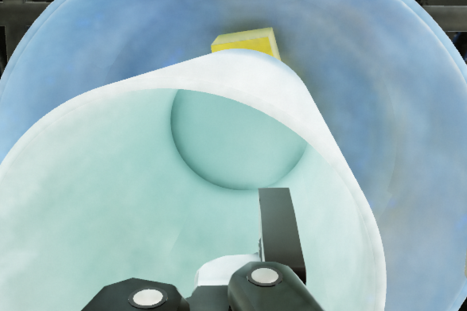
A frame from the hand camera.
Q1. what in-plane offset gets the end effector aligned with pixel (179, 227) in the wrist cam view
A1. It needs 1.9 in to the left and 1.5 in down.

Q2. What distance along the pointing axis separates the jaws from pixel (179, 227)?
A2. About 3.1 in, forward only.

